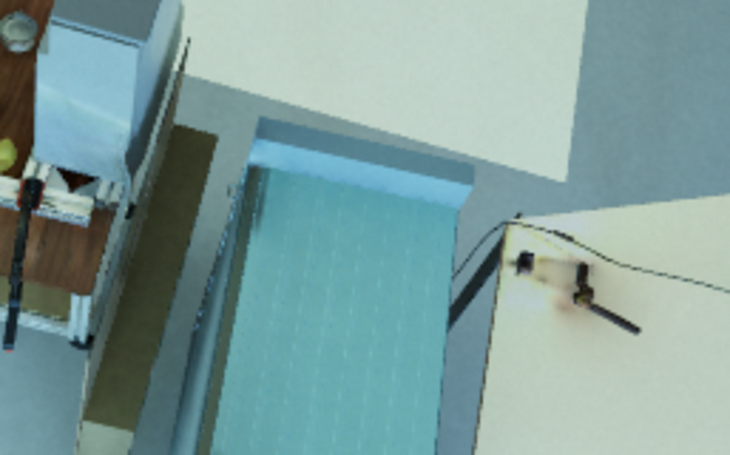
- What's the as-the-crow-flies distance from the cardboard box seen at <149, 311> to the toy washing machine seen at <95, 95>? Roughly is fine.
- 0.5 meters
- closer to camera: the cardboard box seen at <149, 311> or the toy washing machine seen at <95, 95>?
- the toy washing machine
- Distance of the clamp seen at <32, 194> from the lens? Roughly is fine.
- 2.3 meters
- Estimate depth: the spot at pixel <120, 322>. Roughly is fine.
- 2.5 meters
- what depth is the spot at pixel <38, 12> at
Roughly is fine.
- 2.5 meters
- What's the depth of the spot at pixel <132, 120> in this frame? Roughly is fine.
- 2.2 meters
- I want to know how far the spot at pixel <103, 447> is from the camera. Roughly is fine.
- 2.5 meters
